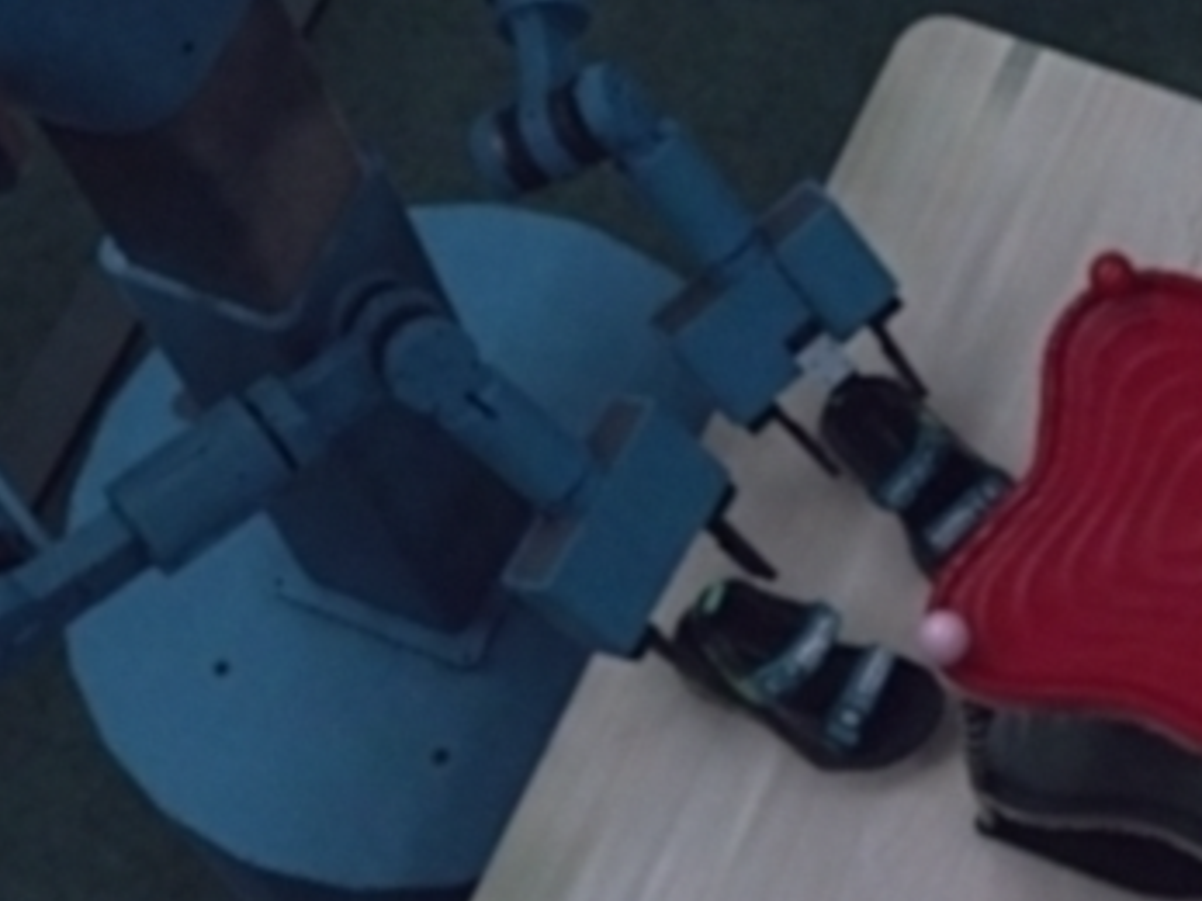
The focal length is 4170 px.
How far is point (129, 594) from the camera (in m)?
3.164
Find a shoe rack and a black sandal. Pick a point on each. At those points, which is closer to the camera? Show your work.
Shoe rack: pixel (1186, 462), depth ≈ 241.3 cm
Black sandal: pixel (840, 708), depth ≈ 268.1 cm
Comparison: 241.3 < 268.1
Answer: shoe rack
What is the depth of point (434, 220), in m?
3.294
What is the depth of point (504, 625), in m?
3.132
